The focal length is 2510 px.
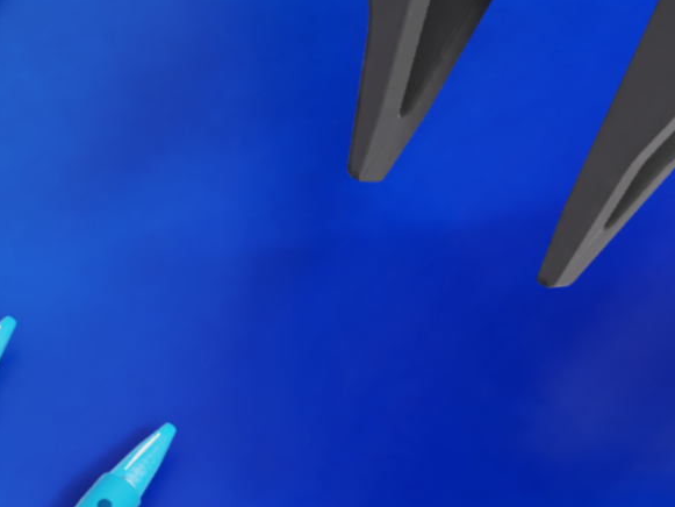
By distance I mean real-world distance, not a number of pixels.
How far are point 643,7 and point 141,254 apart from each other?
6.02 inches

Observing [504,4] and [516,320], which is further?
[504,4]

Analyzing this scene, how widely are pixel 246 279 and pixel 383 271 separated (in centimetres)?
3.3

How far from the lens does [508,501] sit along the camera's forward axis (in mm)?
561

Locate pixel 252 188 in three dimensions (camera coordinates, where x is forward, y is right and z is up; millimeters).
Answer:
(615, -21, 16)

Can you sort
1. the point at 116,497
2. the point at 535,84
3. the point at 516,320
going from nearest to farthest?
the point at 116,497, the point at 516,320, the point at 535,84

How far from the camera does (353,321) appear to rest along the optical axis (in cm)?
59.1

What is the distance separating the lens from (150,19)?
649mm

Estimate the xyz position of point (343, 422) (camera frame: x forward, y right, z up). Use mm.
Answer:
(573, 1, -39)

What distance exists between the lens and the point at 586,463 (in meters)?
0.568

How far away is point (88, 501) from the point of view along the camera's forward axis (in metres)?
0.544

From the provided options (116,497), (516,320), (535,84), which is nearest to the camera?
(116,497)

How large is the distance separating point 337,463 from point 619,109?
132 mm

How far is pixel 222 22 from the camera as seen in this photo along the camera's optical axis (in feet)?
2.130

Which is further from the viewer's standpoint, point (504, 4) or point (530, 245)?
point (504, 4)

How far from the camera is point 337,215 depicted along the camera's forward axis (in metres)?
0.611

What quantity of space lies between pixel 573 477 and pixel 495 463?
0.018 m

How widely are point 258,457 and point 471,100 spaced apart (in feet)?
0.396

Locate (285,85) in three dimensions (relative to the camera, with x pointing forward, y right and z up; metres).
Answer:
(0.636, -0.013, 0.043)

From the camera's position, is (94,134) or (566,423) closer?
(566,423)

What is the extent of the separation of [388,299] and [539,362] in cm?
3.9

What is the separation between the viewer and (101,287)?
1.951ft

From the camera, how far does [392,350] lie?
586 millimetres
